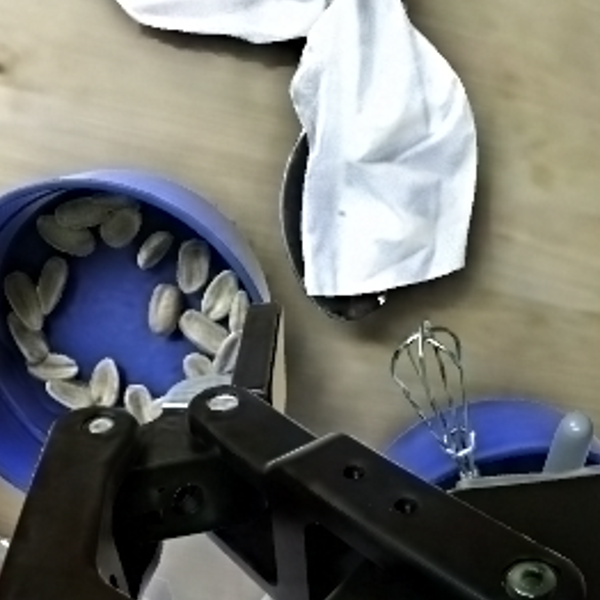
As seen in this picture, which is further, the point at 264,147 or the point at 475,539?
the point at 264,147

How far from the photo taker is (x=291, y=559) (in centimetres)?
9.7

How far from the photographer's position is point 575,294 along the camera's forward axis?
0.25 meters

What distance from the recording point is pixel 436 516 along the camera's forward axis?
81 millimetres

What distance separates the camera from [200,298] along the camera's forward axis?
0.24m

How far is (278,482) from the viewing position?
0.308 feet

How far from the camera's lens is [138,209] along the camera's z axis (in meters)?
0.23

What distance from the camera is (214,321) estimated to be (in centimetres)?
24.3

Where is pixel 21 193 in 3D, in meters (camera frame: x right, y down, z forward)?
(-0.075, -0.027, 0.186)

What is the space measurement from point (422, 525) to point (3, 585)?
0.158 ft

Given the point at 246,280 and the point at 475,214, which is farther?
the point at 475,214

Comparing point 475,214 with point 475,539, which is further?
point 475,214

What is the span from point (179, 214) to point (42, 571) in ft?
0.40

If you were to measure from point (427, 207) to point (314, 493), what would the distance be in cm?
14.2

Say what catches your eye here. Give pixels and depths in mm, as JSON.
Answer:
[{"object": "blue container", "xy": [10, 401], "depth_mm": 237}]

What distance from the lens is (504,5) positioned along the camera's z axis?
215 millimetres

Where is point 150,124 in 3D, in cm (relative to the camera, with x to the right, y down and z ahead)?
(-4.9, -5.6, 22.9)

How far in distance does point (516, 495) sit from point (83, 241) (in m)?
0.18
